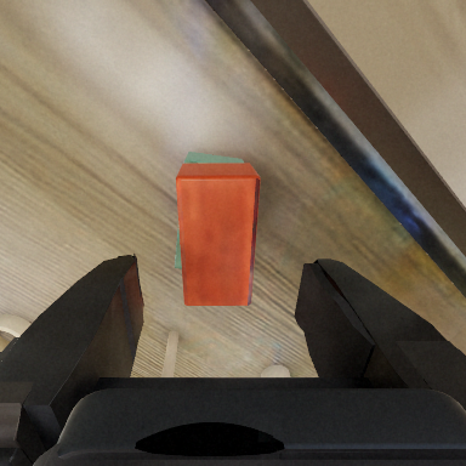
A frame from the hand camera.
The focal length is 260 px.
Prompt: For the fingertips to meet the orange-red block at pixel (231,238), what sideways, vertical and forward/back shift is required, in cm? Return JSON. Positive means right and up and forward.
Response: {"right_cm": 0.5, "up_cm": 0.6, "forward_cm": 2.0}

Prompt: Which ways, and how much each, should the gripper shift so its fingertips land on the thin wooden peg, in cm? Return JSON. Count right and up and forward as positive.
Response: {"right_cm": -3.6, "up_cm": -13.4, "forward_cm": 8.8}

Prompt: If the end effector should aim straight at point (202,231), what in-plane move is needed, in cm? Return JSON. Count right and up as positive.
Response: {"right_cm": -0.7, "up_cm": 1.0}

